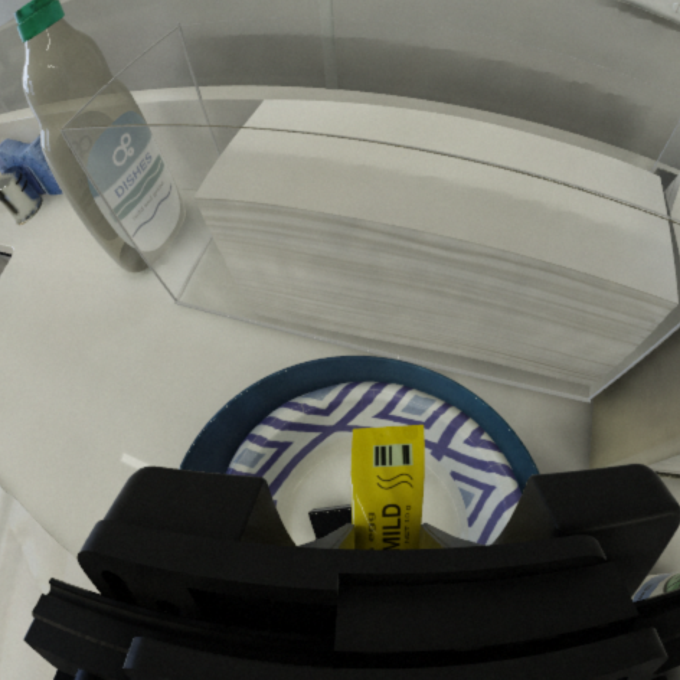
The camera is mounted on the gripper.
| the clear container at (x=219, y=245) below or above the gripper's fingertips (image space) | above |
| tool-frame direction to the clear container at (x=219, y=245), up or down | up |
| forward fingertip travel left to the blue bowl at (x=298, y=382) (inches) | 2.7 |
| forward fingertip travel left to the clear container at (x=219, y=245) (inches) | 4.0 |
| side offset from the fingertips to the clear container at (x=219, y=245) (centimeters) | 8.5 to the left |
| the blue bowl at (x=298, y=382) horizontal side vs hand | left |
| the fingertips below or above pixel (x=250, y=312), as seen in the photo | below |
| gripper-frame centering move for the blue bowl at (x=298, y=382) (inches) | 1.6 to the left, 1.1 up |
